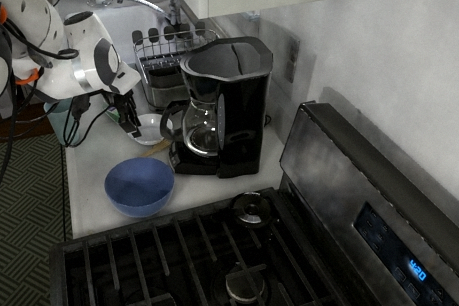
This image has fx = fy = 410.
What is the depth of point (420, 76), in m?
0.703
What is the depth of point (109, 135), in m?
1.242
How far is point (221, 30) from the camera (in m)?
1.636
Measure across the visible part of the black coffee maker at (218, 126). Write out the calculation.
True size ~ 36.0 cm
Edge pixels: (212, 175), (229, 37)
Size in the image = sqrt((229 - 212)**2 + (175 - 37)**2) = 139 px
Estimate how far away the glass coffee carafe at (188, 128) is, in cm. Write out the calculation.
True size ~ 13.5 cm
Edge pixels: (188, 98), (188, 148)
Size in the image = 148 - 98 = 50 px
Distance from the camera = focal length * true size / size in the image = 410 * 13.5 / 50 = 110.7 cm
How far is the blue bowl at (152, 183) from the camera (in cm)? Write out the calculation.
True size ~ 17.0 cm
Edge pixels: (104, 187), (173, 187)
Size in the image = 173 - 104 = 69 px
Distance from the camera = focal length * true size / size in the image = 410 * 17.0 / 69 = 101.0 cm
